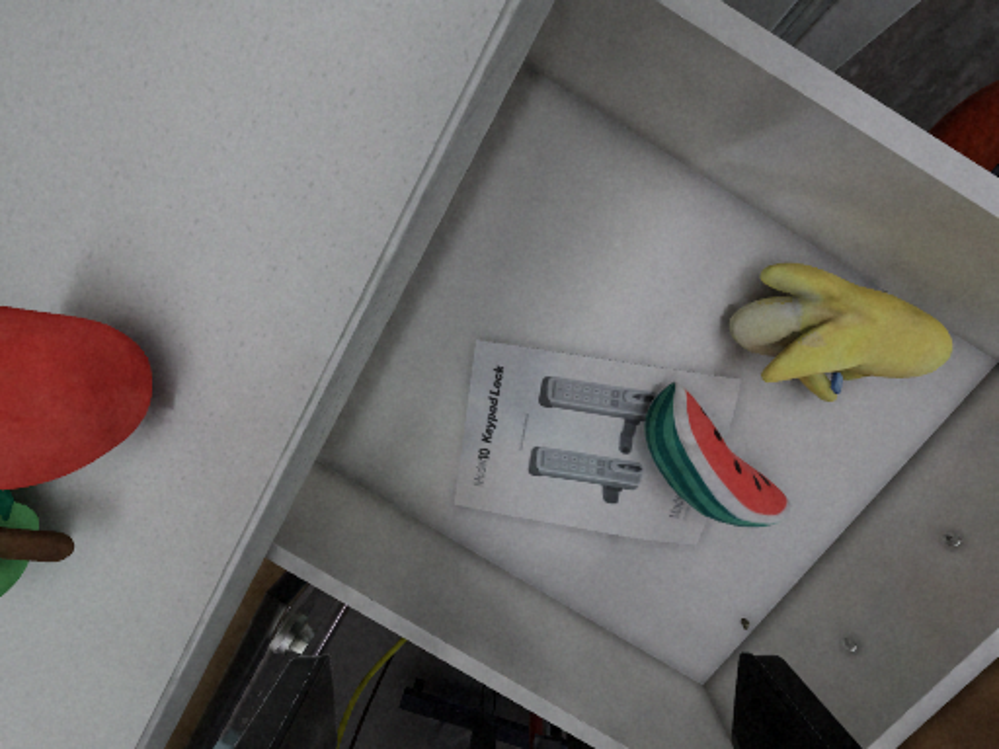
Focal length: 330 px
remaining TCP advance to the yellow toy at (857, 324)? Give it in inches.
Approx. 5.5 in.
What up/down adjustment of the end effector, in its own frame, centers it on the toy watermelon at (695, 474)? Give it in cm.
2.9 cm down.
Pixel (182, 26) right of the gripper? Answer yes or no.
No.
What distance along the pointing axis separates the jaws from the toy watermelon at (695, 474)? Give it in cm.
Approx. 15.6 cm.
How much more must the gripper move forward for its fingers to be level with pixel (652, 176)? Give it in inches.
Approx. 7.9 in.
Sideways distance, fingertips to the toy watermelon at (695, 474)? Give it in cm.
13.0 cm to the right.
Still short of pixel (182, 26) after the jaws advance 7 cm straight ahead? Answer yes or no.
No.
